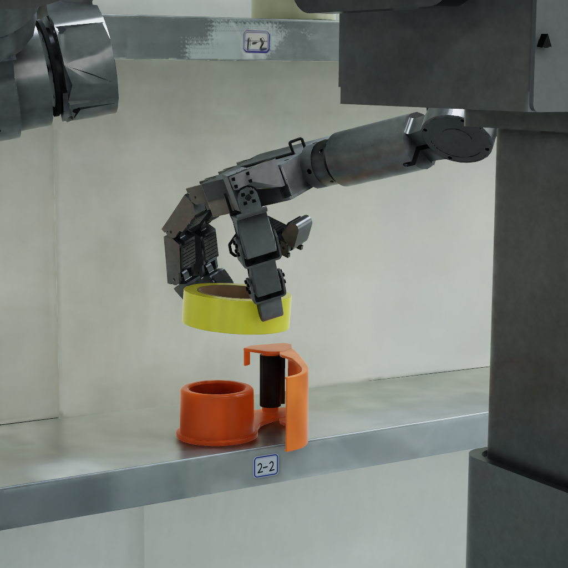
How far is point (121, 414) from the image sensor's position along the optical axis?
143.8 cm

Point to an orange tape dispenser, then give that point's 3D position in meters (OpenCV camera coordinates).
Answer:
(213, 408), at (-0.067, 0.118, 1.310)

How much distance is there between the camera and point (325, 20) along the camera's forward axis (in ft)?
4.223

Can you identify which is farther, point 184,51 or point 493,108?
point 184,51

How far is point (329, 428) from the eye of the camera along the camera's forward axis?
1.385 meters

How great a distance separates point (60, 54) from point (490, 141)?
0.420 m

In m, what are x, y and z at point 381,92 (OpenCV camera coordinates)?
(0.056, -0.110, 0.790)

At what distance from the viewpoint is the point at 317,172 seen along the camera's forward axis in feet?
4.095

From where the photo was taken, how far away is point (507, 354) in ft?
2.818

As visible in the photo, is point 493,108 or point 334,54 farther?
point 334,54

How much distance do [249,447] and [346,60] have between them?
57.8 cm

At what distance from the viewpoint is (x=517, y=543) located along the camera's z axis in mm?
851

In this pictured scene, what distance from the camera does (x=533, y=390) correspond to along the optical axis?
84.1 centimetres

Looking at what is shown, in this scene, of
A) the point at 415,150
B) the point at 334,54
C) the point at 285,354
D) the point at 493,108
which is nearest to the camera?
the point at 493,108

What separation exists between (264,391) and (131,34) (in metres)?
0.417

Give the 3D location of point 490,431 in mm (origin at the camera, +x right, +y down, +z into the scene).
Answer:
(131, 94, 879)

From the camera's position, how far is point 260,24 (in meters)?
1.251

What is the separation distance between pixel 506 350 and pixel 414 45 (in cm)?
21.0
